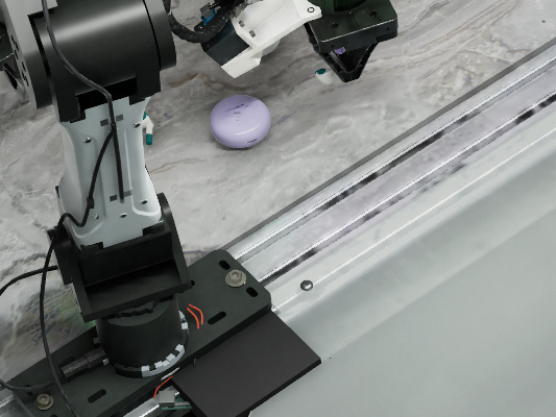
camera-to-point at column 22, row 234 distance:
5.8 feet.
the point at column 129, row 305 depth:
5.3 feet.
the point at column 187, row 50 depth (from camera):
6.2 feet.
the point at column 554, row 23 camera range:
6.2 feet.
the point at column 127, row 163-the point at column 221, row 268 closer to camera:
The point at column 127, row 163.
